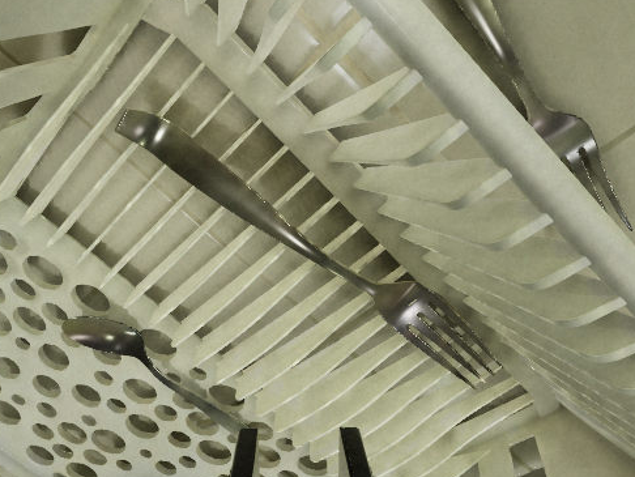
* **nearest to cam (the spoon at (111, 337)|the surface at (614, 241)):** The surface at (614, 241)
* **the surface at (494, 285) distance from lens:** 7.9 inches
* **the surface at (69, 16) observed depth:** 7.7 inches
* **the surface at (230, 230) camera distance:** 11.4 inches
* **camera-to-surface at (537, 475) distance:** 64.9 inches
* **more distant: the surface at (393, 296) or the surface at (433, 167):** The surface at (393, 296)
